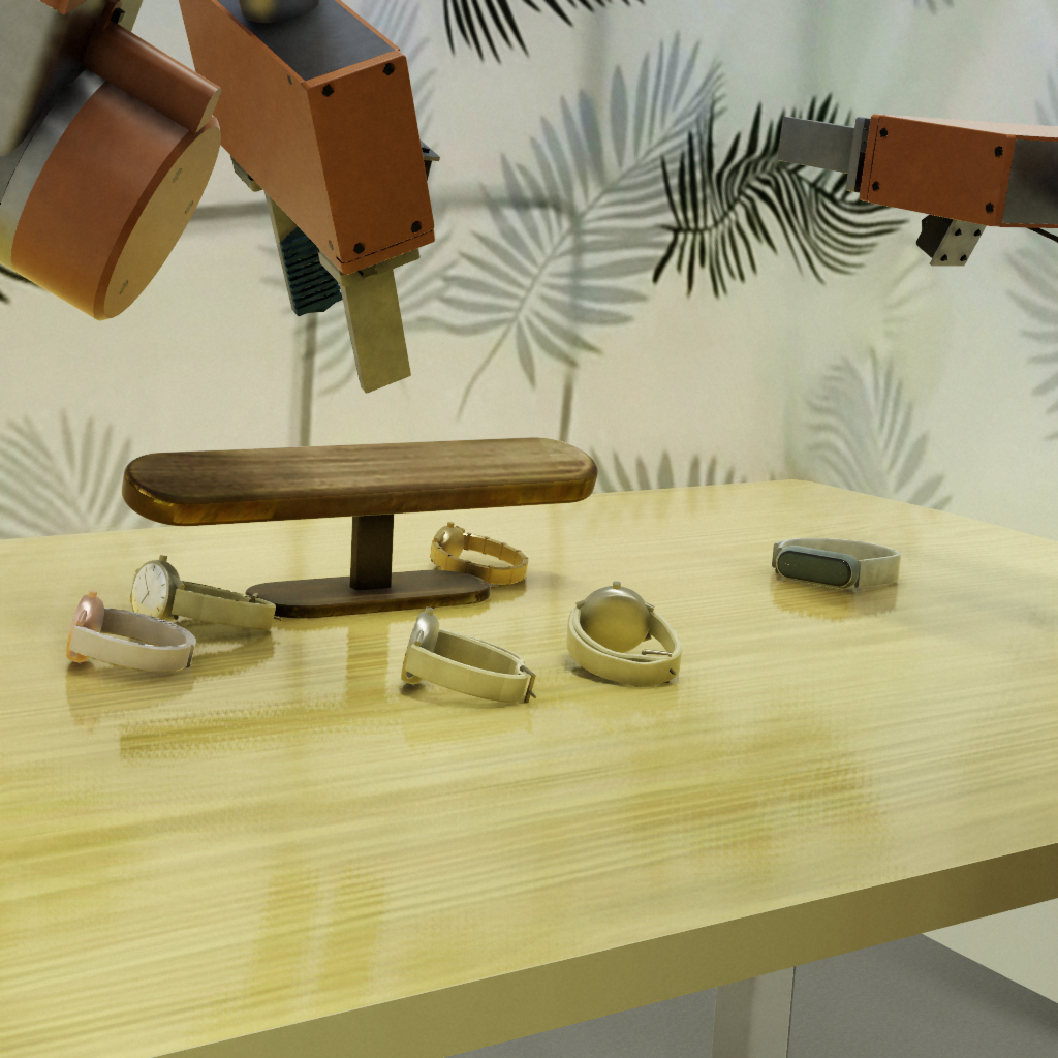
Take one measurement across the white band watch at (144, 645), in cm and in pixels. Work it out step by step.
Actual size ≈ 5.4 cm
Edges: (72, 622), (191, 661)
Apparent size = √((191 - 72)² + (661 - 622)²) = 125 px
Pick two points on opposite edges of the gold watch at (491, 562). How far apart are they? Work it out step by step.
Actual size ≈ 5.6 cm
Edges: (433, 539), (525, 576)
Apparent size = √((525 - 433)² + (576 - 539)²) = 99 px
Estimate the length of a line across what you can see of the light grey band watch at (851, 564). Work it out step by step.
Actual size ≈ 7.1 cm
Edges: (772, 557), (899, 569)
Apparent size = √((899 - 772)² + (569 - 557)²) = 128 px
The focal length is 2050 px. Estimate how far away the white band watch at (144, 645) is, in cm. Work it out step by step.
Distance from the camera = focal length · actual size / apparent size = 2050 · 5.4 / 125 = 88.6 cm
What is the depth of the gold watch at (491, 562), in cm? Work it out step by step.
Distance from the camera = focal length · actual size / apparent size = 2050 · 5.6 / 99 = 116.0 cm
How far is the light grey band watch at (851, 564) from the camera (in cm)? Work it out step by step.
Distance from the camera = focal length · actual size / apparent size = 2050 · 7.1 / 128 = 113.7 cm
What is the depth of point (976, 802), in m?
0.776
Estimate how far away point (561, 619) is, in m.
1.022
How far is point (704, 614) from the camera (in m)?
1.049
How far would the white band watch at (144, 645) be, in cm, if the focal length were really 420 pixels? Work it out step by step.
Distance from the camera = focal length · actual size / apparent size = 420 · 5.4 / 125 = 18.1 cm
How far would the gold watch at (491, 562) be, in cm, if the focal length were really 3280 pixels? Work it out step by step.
Distance from the camera = focal length · actual size / apparent size = 3280 · 5.6 / 99 = 185.5 cm
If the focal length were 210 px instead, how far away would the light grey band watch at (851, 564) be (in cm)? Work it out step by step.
Distance from the camera = focal length · actual size / apparent size = 210 · 7.1 / 128 = 11.6 cm
